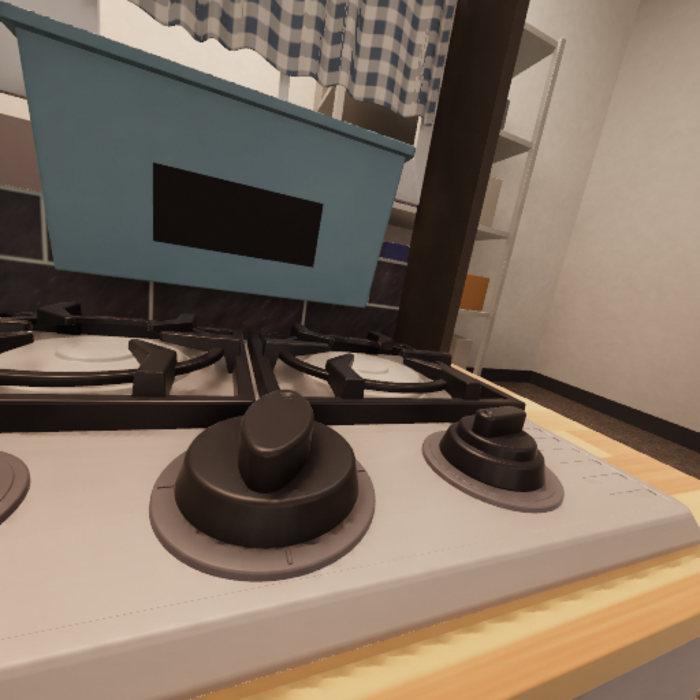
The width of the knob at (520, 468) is 3.0 cm.
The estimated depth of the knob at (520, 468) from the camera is 10.3 cm.
